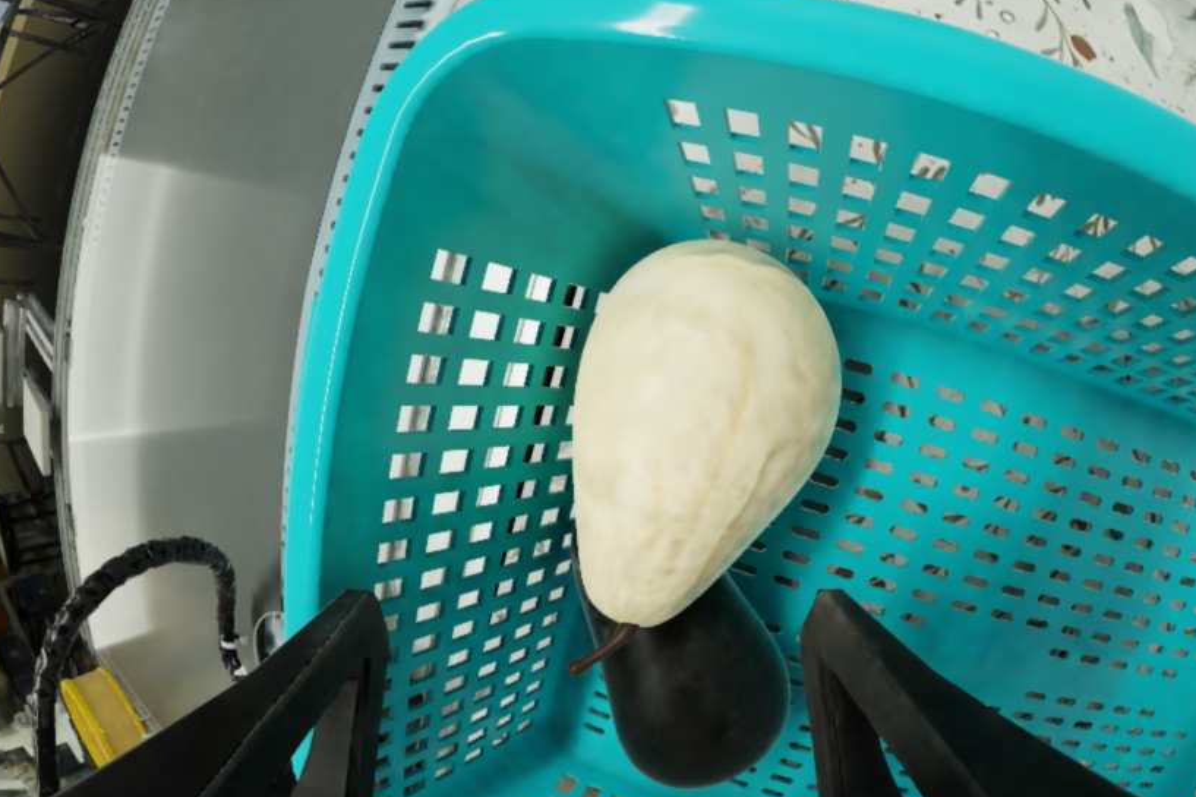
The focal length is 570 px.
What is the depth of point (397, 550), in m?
0.230
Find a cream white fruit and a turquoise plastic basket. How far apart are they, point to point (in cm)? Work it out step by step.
Cream white fruit: pixel (701, 444), depth ≈ 10.6 cm
Turquoise plastic basket: pixel (501, 169), depth ≈ 10.7 cm
Offset across the image ≈ 6.7 cm
Depth offset = 10.7 − 10.6 = 0.1 cm
Distance = √(offset across the image² + depth offset²) = √(6.7² + 0.1²) = 6.7 cm
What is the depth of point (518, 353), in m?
0.130
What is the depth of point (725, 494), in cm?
10.8
